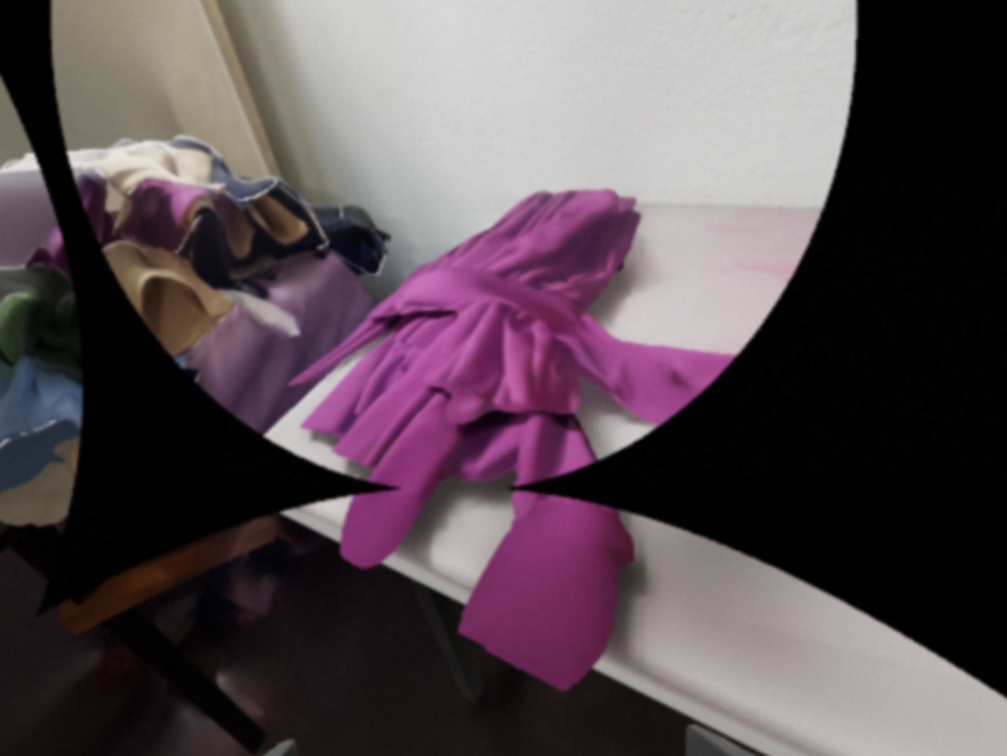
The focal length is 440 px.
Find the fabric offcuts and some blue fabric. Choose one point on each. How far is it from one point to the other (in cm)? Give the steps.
Fabric offcuts: at (173, 220), depth ≈ 43.8 cm
Blue fabric: at (38, 413), depth ≈ 34.1 cm
Difference in the image plane ≈ 18.9 cm
Depth difference = 43.8 − 34.1 = 9.7 cm
Straight-line distance = √(difference in the image plane² + depth difference²) = √(18.9² + 9.7²) = 21.2 cm
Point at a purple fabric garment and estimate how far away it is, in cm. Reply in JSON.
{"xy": [396, 446], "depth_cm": 31.1}
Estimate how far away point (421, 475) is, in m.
0.29
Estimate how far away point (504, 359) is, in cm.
34.1
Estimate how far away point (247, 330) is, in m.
0.52
